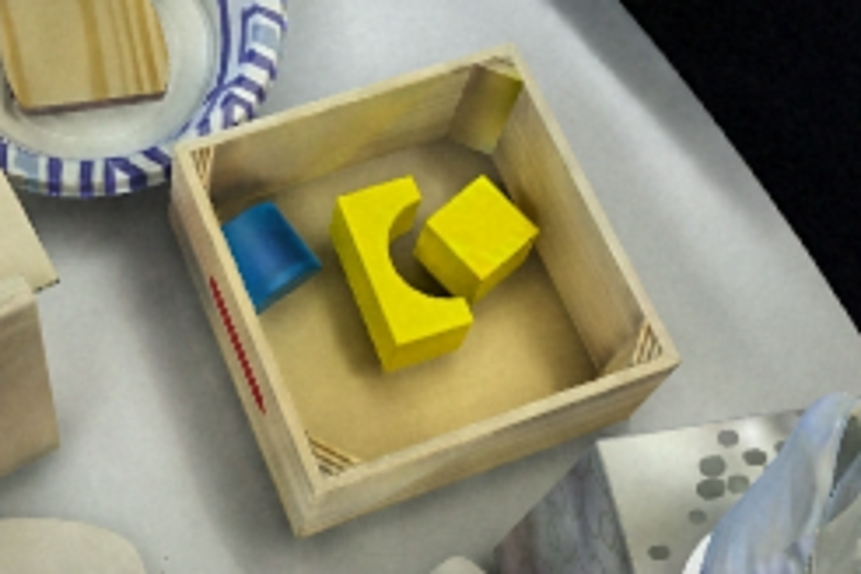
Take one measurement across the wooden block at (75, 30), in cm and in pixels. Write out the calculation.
True size ≈ 6.3 cm
Edges: (0, 39), (160, 21)
Apparent size = √((160 - 0)² + (39 - 21)²) = 161 px
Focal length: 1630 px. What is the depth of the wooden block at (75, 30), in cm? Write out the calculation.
Distance from the camera = focal length × true size / apparent size = 1630 × 6.3 / 161 = 63.8 cm
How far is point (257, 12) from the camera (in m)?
0.619
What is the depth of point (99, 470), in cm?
57.7
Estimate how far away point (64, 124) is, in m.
0.634
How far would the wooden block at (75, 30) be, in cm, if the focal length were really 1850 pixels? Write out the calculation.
Distance from the camera = focal length × true size / apparent size = 1850 × 6.3 / 161 = 72.4 cm
